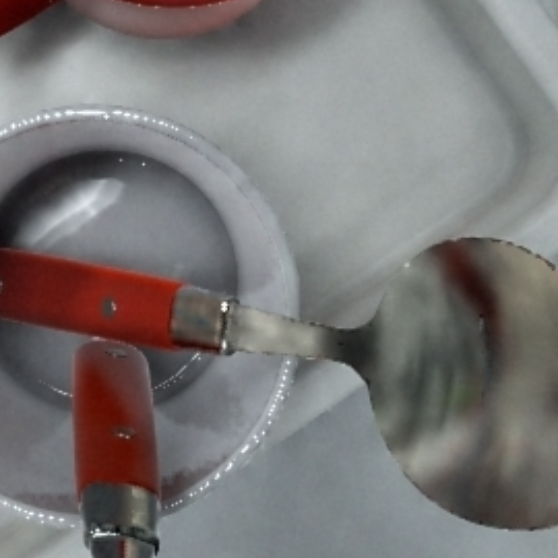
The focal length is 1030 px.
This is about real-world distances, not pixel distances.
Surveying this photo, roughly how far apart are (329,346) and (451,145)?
0.409ft

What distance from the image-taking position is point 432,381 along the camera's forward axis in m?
0.177

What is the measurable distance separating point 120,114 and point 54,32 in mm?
102

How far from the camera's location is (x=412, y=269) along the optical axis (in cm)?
17.8

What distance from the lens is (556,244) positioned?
0.918 feet

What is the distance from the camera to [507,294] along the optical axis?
16.1 centimetres

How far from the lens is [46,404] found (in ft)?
0.910

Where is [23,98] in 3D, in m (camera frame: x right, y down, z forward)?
(-0.072, -0.051, 0.282)

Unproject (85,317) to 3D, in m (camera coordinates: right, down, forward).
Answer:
(-0.044, 0.009, 0.233)

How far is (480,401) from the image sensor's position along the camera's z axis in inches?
6.68

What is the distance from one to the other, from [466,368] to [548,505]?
1.29 inches

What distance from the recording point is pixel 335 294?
29.8cm

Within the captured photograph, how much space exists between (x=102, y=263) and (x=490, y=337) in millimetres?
140

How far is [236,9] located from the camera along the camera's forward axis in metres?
0.266

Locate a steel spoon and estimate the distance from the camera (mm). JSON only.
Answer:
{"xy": [478, 381], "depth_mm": 171}

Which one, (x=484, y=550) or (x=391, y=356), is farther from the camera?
(x=484, y=550)
